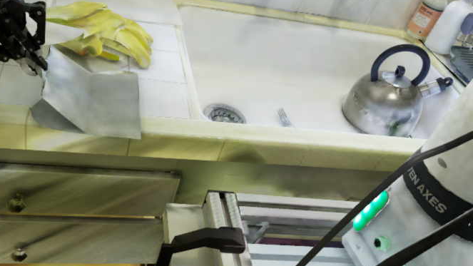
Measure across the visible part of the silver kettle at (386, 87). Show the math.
True size ≈ 16.5 cm
Endpoints: (363, 75), (422, 106)
Apparent size = √((422 - 363)² + (106 - 75)²) = 67 px
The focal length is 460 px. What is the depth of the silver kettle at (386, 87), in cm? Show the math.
Depth = focal length × true size / apparent size = 460 × 16.5 / 67 = 113.3 cm
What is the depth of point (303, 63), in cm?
132.6
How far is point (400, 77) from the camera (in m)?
1.16
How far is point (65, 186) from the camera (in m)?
0.79
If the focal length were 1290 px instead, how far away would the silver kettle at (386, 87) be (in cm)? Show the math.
Depth = focal length × true size / apparent size = 1290 × 16.5 / 67 = 317.7 cm
